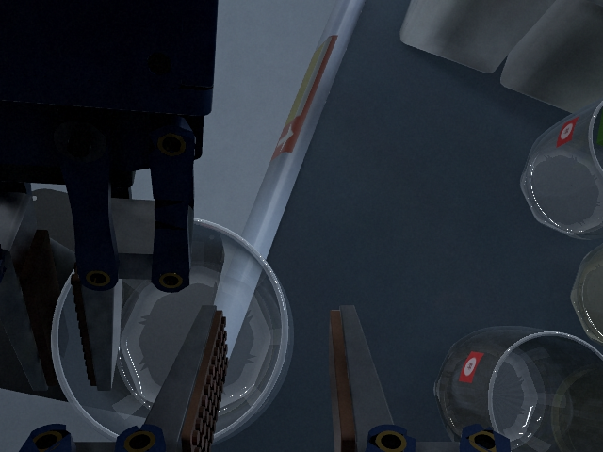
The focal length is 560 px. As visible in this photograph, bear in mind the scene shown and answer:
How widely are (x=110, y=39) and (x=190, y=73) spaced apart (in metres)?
0.015

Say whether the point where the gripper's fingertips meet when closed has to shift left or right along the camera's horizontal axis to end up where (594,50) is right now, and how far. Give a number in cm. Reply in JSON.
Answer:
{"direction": "right", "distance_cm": 19.4}

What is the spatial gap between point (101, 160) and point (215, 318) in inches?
2.42

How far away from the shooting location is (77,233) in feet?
0.443

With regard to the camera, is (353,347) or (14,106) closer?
(14,106)

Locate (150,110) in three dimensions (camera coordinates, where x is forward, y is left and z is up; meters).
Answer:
(0.110, 0.029, 0.022)

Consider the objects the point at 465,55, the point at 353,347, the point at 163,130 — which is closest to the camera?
the point at 163,130

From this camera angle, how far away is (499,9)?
0.361 meters

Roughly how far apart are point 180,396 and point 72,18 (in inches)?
3.27

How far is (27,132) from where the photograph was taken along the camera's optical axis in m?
0.120

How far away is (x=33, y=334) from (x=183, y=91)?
10.1 cm

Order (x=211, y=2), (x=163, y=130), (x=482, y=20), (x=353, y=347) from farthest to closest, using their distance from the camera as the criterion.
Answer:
(x=482, y=20) → (x=353, y=347) → (x=163, y=130) → (x=211, y=2)

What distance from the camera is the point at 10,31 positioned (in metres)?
0.097

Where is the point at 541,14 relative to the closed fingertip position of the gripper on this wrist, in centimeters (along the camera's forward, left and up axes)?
(18.4, -15.8, 16.8)

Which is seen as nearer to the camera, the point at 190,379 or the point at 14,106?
the point at 14,106

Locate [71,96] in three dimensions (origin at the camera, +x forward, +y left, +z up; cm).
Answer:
(10.6, 4.3, 2.4)

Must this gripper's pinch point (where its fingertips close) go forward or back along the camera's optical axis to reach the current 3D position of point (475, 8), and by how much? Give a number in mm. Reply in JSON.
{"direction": "forward", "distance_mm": 195}

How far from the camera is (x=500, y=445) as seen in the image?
11.0 cm

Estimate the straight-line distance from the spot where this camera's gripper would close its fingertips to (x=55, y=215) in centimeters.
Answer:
137.6

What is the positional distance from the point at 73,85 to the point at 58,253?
94.8 cm

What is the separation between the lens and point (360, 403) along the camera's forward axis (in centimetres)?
12.8

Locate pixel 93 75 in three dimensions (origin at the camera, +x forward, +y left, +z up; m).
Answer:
(0.104, 0.038, 0.028)

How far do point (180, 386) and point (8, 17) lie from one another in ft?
0.280

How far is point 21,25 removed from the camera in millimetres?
96

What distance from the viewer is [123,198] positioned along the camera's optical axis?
16.3 centimetres

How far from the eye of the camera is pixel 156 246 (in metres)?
0.140

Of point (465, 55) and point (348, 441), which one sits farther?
point (465, 55)
